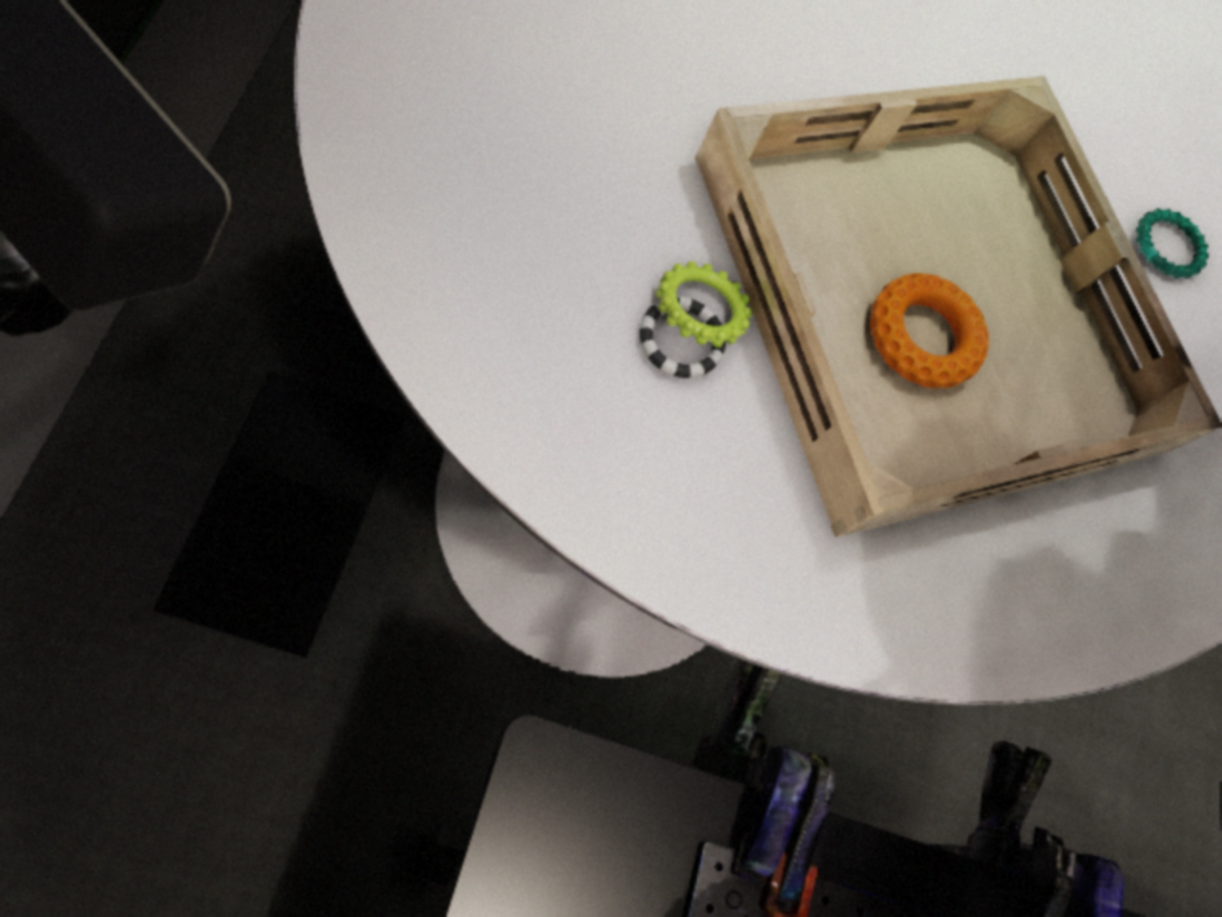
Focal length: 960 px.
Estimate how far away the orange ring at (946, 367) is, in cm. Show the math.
Real size ~ 8.6 cm
Opposite edges: (870, 330), (987, 330)
Size in pixels = 987 - 870 = 117 px
Distance = focal length * real size / size in pixels = 960 * 8.6 / 117 = 70.6 cm
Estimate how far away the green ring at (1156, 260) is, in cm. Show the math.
Real size ~ 6.3 cm
Opposite edges: (1143, 215), (1200, 272)
Size in pixels = sqrt((1200 - 1143)**2 + (272 - 215)**2) = 81 px
Distance = focal length * real size / size in pixels = 960 * 6.3 / 81 = 74.7 cm
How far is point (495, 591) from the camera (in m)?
1.626
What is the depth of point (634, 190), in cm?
68.8
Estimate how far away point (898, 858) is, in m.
0.665
